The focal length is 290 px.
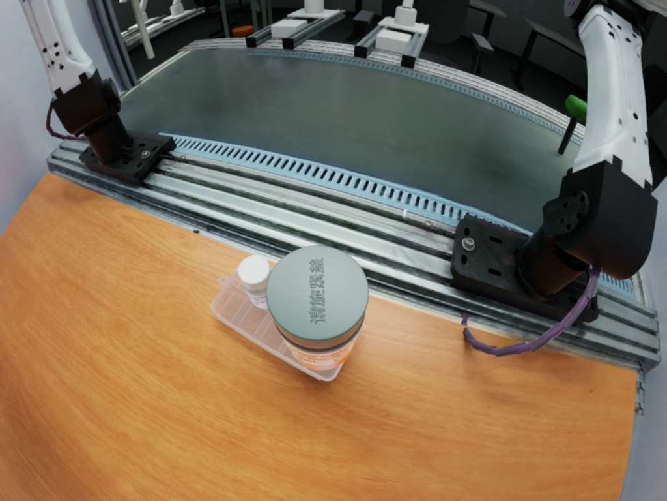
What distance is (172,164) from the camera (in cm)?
36.5

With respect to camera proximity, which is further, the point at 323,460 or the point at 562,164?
the point at 562,164

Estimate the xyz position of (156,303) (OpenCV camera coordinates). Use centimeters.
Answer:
(-18.6, 5.6, 25.9)

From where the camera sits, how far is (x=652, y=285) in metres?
0.273

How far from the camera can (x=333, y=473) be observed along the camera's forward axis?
0.615 ft

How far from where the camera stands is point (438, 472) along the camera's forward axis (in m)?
0.185

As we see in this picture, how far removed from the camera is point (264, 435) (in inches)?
7.98

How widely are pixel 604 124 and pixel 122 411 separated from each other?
49.5 centimetres

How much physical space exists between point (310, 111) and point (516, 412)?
1.643 ft

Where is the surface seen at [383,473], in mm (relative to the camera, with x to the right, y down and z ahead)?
(42, 185, 187)

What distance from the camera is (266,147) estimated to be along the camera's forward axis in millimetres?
388

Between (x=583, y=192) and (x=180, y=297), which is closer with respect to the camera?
(x=583, y=192)

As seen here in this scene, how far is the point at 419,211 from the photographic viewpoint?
33.0cm

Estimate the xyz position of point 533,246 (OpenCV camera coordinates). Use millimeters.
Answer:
(188, -3, 226)

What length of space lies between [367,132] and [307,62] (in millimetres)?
307

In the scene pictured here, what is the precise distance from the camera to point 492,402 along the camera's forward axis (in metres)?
0.216

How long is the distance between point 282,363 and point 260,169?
24.1 cm

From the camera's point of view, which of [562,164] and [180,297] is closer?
[180,297]

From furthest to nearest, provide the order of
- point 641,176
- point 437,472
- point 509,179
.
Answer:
1. point 509,179
2. point 437,472
3. point 641,176

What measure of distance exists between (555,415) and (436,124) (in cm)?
45.3

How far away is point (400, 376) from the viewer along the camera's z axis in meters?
0.232

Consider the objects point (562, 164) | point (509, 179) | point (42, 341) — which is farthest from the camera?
point (562, 164)

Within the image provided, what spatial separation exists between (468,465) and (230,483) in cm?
20.7
